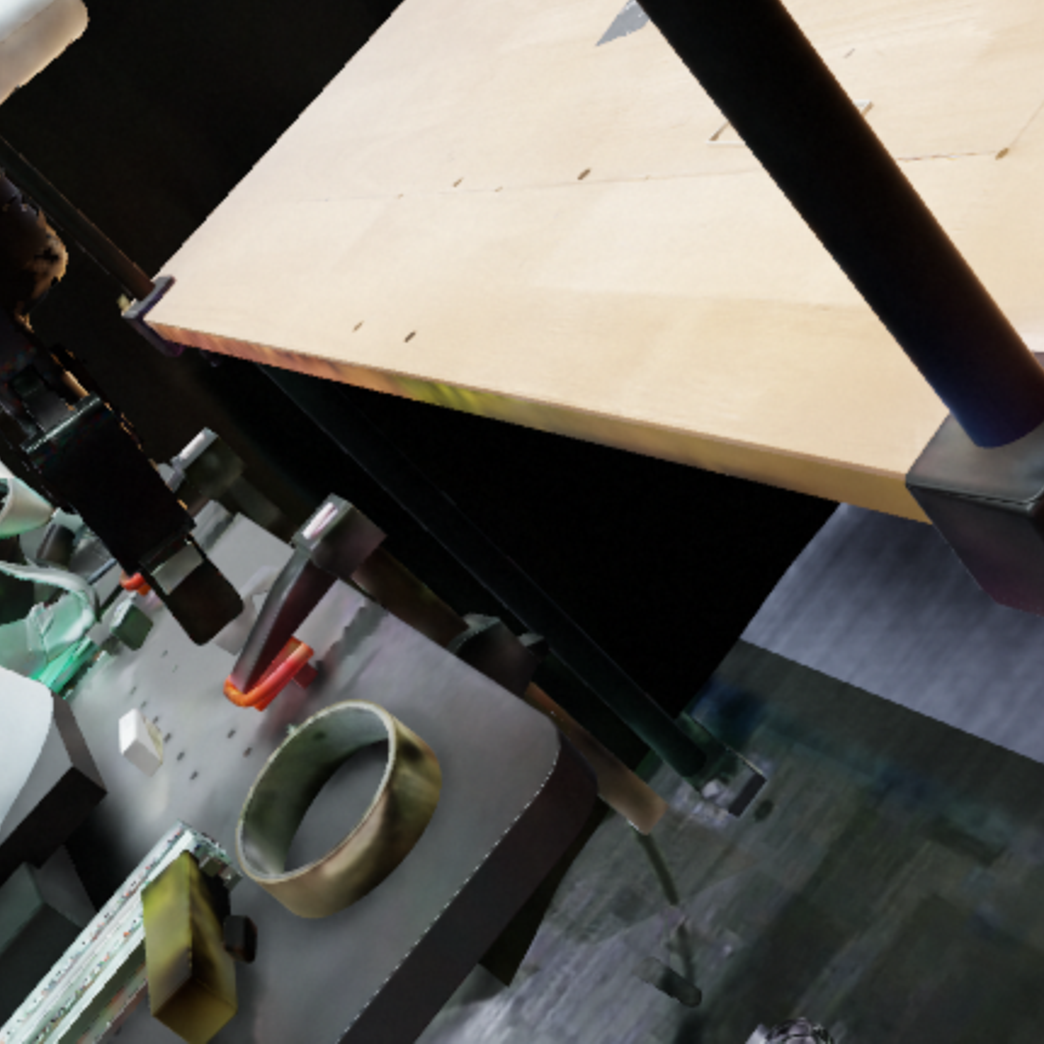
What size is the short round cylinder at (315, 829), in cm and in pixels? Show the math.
Actual size ≈ 8.0 cm
Edge pixels: (266, 890), (402, 723)
Apparent size = √((402 - 266)² + (890 - 723)²) = 215 px
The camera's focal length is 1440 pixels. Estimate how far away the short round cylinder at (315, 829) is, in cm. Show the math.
Depth = focal length × actual size / apparent size = 1440 × 8.0 / 215 = 53.6 cm
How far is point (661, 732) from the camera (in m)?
1.62
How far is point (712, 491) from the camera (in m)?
1.76
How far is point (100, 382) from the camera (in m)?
1.44
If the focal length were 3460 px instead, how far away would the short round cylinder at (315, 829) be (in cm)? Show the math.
Depth = focal length × actual size / apparent size = 3460 × 8.0 / 215 = 128.7 cm
